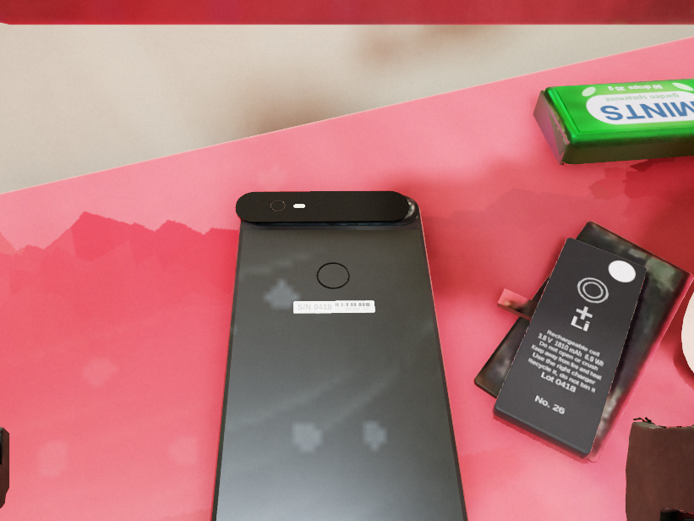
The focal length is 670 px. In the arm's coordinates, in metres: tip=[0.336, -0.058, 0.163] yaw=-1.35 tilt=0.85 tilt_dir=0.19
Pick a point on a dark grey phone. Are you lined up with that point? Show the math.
Dark grey phone: pixel (347, 435)
Where the gripper would land, going straight down: below the image
Offset right in the image ~ 0.010 m
Offset up in the image ~ 0.056 m
Image right, in the arm's axes = (cos(yaw), sin(yaw)) = (cos(-1.35), sin(-1.35)) = (0.219, -0.976)
Image up, in the arm's axes = (-sin(yaw), cos(yaw)) = (0.976, 0.219)
Move = offset right * image right + offset up * image up = 0.010 * (0.219, -0.976) + 0.056 * (0.976, 0.219) = (0.057, 0.003) m
Goal = tip + move = (0.336, -0.058) + (0.057, 0.003) = (0.393, -0.055) m
Distance to move = sqrt(0.057**2 + 0.003**2) = 0.057 m
Lined up (within 0.02 m)? 0.057 >= 0.02, so no
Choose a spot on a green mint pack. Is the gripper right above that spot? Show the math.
Green mint pack: pixel (691, 108)
Where the gripper would land, going straight down: below the image
Offset right in the image ~ 0.176 m
Offset up in the image ~ 0.218 m
Image right, in the arm's axes = (cos(yaw), sin(yaw)) = (cos(-1.35), sin(-1.35)) = (0.219, -0.976)
Image up, in the arm's axes = (-sin(yaw), cos(yaw)) = (0.976, 0.219)
Move = offset right * image right + offset up * image up = 0.176 * (0.219, -0.976) + 0.218 * (0.976, 0.219) = (0.251, -0.124) m
Goal = tip + move = (0.336, -0.058) + (0.251, -0.124) = (0.587, -0.182) m
Distance to move = sqrt(0.251**2 + (-0.124)**2) = 0.280 m
Lined up (within 0.02 m)? 0.280 >= 0.02, so no
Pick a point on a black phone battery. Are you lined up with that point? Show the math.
Black phone battery: pixel (589, 281)
Where the gripper would land, going straight down: below the image
Offset right in the image ~ 0.105 m
Offset up in the image ~ 0.121 m
Image right, in the arm's axes = (cos(yaw), sin(yaw)) = (cos(-1.35), sin(-1.35)) = (0.219, -0.976)
Image up, in the arm's axes = (-sin(yaw), cos(yaw)) = (0.976, 0.219)
Move = offset right * image right + offset up * image up = 0.105 * (0.219, -0.976) + 0.121 * (0.976, 0.219) = (0.141, -0.076) m
Goal = tip + move = (0.336, -0.058) + (0.141, -0.076) = (0.477, -0.134) m
Distance to move = sqrt(0.141**2 + (-0.076)**2) = 0.160 m
Lined up (within 0.02 m)? 0.160 >= 0.02, so no
